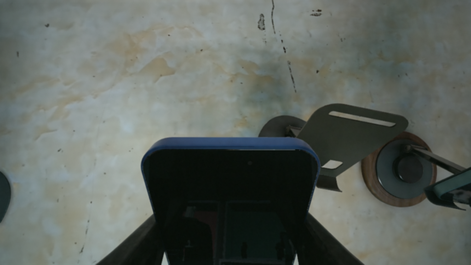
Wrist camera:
| fingers to the phone stand at x=392, y=164 forward along the approach axis | 10.5 centimeters. |
| the phone stand at x=392, y=164 lateral displacement from the fingertips | 19.2 centimeters right. |
